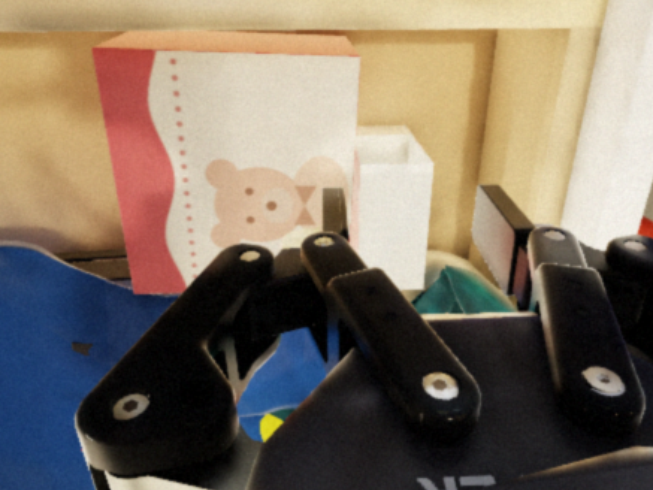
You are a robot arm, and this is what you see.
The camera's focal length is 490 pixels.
Query: Can you see whether pixel [441, 380] or pixel [601, 236] is farther from the camera?
Result: Looking at pixel [441, 380] and pixel [601, 236], the one further back is pixel [601, 236].
Query: Can you see whether pixel [192, 54] or pixel [87, 111] is farther from the camera?
Result: Looking at pixel [192, 54] and pixel [87, 111], the one further back is pixel [87, 111].
Query: Can you see whether pixel [628, 112] or pixel [253, 360] is farther from the camera?
Result: Looking at pixel [628, 112] and pixel [253, 360], the one further back is pixel [628, 112].
Query: Pixel [441, 380] from pixel [628, 112], distance? Use cm.
Result: As the crow flies, pixel [441, 380] to pixel [628, 112] is 17.4 cm.
Query: distance between pixel [253, 360] and pixel [317, 220]? Use cm.
Result: Pixel [253, 360] and pixel [317, 220] sit about 14.4 cm from each other.
Query: how far away is pixel [317, 220] from the camera in this shot
Use cm.
Result: The picture puts pixel [317, 220] at a depth of 25.9 cm.
